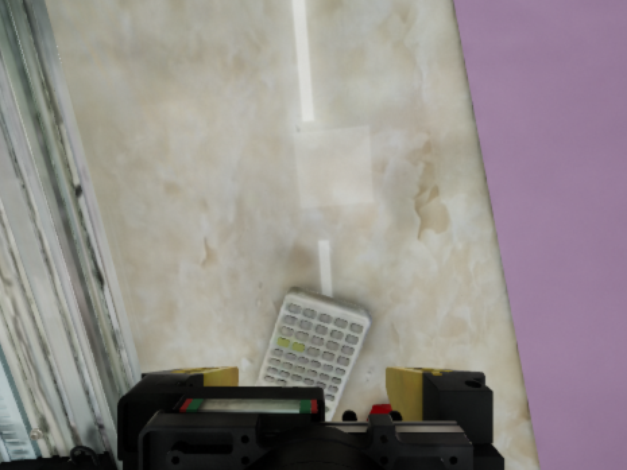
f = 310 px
[INFO] measured depth of the surface at [620, 299] (millimetres): 264
[INFO] dist the surface at [287, 334] to the surface at [384, 229] (millimetres): 123
[INFO] depth reading for the surface at [119, 333] (millimetres): 316
[INFO] the surface at [384, 229] depth estimate (millimetres): 261
[INFO] depth of the surface at [287, 334] (millimetres): 271
[INFO] the surface at [448, 160]–the surface at [119, 333] distance (millimetres): 352
[INFO] d(the surface at [355, 80], the surface at [8, 411]) (millimetres): 465
